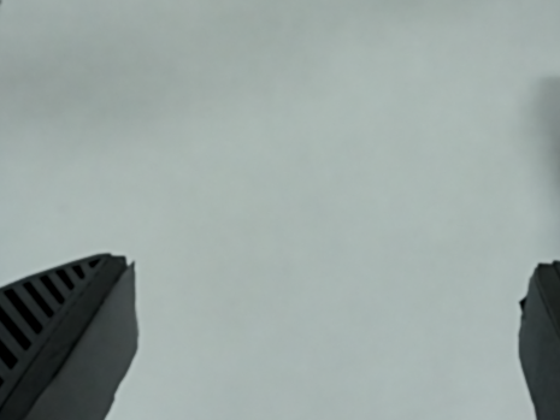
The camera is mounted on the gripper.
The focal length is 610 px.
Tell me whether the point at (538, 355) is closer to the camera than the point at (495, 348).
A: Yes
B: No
A
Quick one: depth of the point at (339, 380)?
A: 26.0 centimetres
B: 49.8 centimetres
A
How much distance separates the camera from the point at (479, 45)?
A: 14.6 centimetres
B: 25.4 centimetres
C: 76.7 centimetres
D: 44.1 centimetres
B
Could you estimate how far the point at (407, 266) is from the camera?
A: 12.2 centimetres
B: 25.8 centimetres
B
